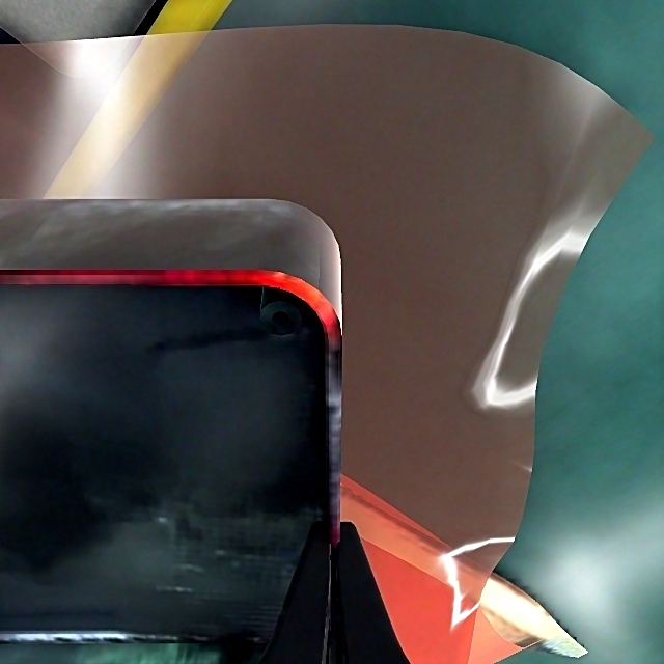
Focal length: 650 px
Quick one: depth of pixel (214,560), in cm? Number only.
15.5
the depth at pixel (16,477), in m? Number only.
0.138
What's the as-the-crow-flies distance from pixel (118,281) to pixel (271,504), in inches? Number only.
3.0
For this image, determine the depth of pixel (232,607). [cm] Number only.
16.7
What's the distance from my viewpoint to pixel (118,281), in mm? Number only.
83
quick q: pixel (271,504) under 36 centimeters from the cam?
yes
